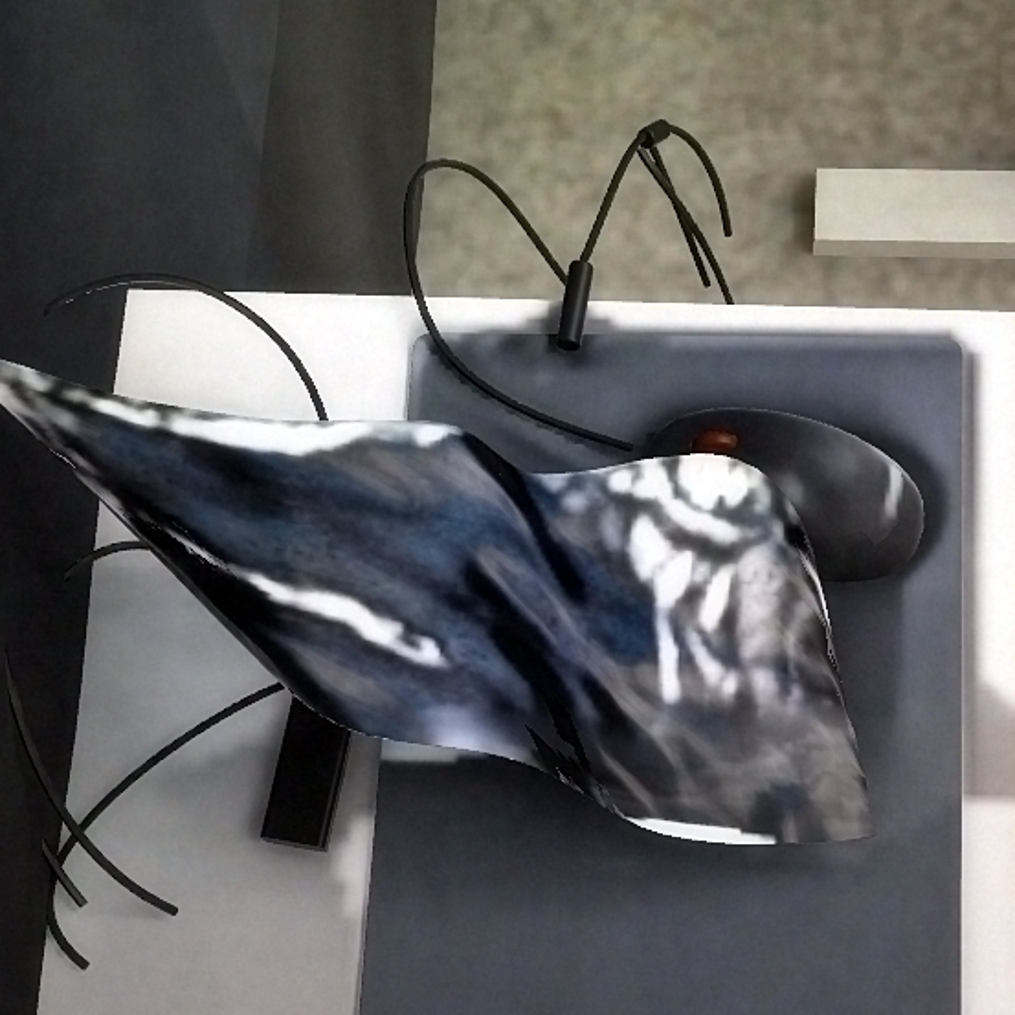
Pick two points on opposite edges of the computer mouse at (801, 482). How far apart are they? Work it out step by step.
Real span ≈ 10.1 cm
Edges: (698, 411), (911, 557)
Span in pixels = √((911 - 698)² + (557 - 411)²) = 258 px
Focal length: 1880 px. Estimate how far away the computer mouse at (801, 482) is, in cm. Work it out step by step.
Distance = focal length · real span / span in pixels = 1880 · 10.1 / 258 = 73.6 cm
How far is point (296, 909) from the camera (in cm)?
72.8
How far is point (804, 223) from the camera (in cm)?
149.9
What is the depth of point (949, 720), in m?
0.721
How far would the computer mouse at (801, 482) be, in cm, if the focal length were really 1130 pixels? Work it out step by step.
Distance = focal length · real span / span in pixels = 1130 · 10.1 / 258 = 44.2 cm
